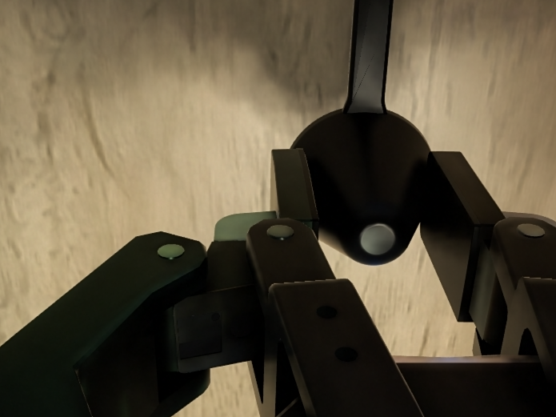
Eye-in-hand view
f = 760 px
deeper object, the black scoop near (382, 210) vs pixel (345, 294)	The black scoop near (382, 210).
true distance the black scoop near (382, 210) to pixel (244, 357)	4.4 centimetres.
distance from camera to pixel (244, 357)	12.9 centimetres.
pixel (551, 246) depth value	12.5 centimetres.
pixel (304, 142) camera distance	17.2 centimetres.
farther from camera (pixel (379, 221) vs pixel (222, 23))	Pixel (222, 23).
